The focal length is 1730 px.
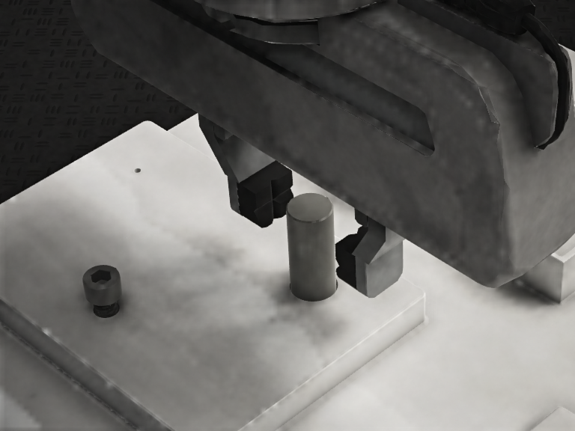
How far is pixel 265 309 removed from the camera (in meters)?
0.601

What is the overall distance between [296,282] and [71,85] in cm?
19.2

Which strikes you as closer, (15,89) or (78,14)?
(78,14)

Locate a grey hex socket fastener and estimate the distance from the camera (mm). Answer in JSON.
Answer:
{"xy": [104, 295], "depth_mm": 592}

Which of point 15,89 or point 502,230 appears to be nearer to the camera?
point 502,230

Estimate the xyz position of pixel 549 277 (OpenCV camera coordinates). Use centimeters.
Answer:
(9.3, 2.2, 61.2)

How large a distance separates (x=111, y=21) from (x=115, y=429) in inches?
5.47

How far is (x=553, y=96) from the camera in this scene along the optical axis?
46.5 cm

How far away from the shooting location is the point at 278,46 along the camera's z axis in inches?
20.85

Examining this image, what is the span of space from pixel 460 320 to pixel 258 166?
90 millimetres

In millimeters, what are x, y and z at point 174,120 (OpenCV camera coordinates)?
(-47, -40, 723)

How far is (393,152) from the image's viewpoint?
0.507 meters

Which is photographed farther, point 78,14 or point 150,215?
point 150,215

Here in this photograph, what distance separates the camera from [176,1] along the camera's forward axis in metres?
0.560

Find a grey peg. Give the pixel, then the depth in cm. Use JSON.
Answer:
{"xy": [314, 221], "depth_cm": 58.1}

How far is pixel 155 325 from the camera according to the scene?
0.597 m

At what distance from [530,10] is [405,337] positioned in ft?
0.570

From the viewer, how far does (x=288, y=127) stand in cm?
54.2

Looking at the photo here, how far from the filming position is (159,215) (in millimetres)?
643
